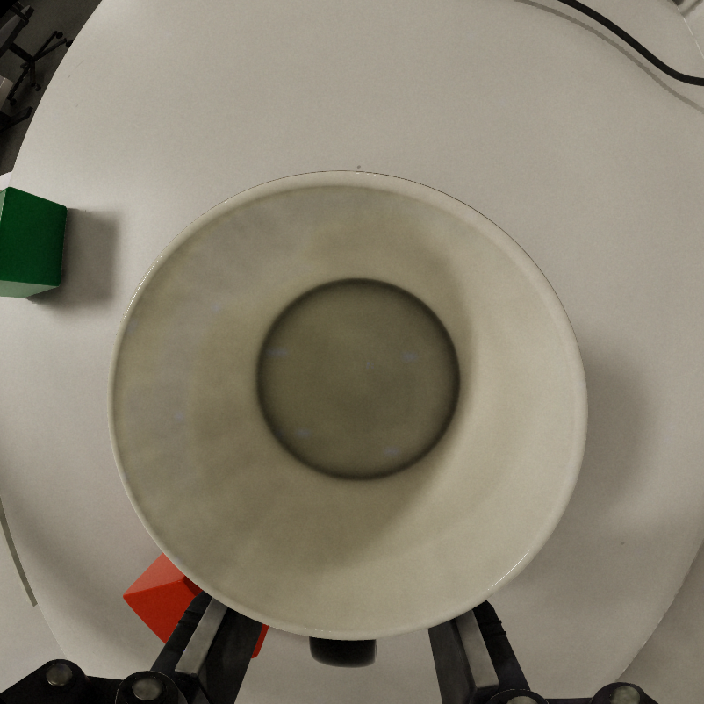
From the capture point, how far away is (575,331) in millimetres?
134

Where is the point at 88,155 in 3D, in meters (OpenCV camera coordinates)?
(-0.166, -0.123, 0.147)

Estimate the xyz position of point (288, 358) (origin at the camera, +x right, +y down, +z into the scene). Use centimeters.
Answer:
(-2.4, 0.2, 13.1)

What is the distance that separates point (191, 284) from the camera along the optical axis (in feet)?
0.212

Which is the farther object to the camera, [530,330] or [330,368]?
[330,368]

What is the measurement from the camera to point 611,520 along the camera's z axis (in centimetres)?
13.6

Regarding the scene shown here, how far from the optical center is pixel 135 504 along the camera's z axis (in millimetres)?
56

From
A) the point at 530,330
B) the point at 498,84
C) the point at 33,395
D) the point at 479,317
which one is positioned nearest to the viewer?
the point at 530,330

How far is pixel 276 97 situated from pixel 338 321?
0.121 m

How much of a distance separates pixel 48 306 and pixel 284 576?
8.13 inches

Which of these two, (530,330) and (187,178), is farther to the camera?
(187,178)

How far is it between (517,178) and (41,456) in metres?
0.326

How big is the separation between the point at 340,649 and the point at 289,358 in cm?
10.0

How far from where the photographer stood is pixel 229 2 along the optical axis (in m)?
0.135

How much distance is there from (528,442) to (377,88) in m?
0.165

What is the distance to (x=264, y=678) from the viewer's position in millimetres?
158

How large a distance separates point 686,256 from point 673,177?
51 mm

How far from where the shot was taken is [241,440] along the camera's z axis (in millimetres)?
108

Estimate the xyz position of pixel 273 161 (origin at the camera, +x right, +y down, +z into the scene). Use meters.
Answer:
(-0.037, -0.087, 0.139)

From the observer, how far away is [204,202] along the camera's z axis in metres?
0.143

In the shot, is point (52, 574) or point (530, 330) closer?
point (530, 330)

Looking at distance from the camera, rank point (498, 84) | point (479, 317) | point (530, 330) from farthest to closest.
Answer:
point (498, 84)
point (479, 317)
point (530, 330)

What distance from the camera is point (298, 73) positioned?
0.136m
